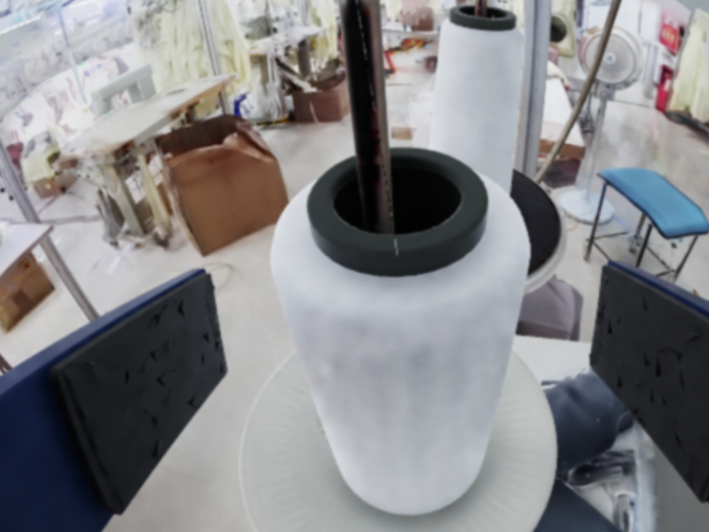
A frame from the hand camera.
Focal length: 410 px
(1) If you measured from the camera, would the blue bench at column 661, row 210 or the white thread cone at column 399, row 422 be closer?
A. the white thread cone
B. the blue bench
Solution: A. the white thread cone
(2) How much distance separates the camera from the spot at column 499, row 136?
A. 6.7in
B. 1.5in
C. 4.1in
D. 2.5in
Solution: A. 6.7in
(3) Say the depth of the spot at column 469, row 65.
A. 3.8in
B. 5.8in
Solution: B. 5.8in
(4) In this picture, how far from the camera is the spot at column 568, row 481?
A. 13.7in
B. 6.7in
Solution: A. 13.7in
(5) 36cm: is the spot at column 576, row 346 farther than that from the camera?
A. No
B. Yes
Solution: B. Yes
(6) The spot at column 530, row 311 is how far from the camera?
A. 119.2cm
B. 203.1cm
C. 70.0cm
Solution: A. 119.2cm
